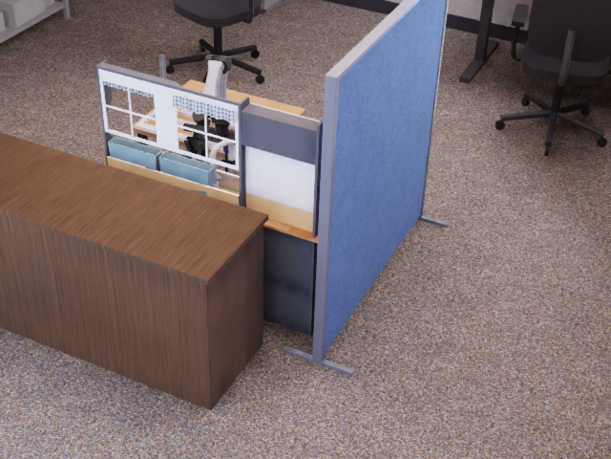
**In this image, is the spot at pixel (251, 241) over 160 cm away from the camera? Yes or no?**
yes

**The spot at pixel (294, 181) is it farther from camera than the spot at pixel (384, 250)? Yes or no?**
no

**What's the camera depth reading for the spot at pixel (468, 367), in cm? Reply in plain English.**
That's 408 cm.

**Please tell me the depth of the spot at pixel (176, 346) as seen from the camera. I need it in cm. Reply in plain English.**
Around 372 cm.

